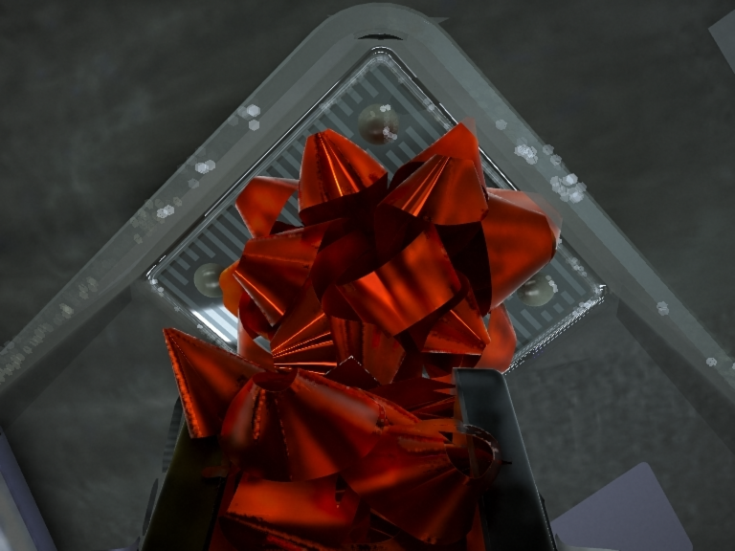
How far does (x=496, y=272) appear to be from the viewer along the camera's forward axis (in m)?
0.142

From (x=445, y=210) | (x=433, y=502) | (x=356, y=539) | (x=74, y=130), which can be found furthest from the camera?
(x=74, y=130)

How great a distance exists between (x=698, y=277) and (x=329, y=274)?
0.086 m

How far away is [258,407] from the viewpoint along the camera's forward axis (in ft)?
0.232

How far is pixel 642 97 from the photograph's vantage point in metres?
0.160

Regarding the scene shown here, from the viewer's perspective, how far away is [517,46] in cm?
15.2

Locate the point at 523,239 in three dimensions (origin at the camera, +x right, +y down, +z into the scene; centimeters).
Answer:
(2.9, -0.7, 14.2)

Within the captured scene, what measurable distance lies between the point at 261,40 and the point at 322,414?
0.103m

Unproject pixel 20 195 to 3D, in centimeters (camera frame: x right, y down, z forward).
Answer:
(-7.7, -1.8, 16.9)

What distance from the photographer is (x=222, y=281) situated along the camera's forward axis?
0.164 m

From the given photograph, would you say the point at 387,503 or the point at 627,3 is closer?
the point at 387,503

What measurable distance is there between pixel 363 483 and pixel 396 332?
0.066 metres

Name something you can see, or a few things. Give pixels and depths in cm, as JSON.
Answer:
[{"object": "red bow", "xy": [299, 424], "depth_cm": 7.1}]

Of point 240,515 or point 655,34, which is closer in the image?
point 240,515

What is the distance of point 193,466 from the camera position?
0.082 m

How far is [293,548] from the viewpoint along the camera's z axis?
0.263 feet

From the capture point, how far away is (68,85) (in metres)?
0.160

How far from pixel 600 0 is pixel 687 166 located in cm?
4.2
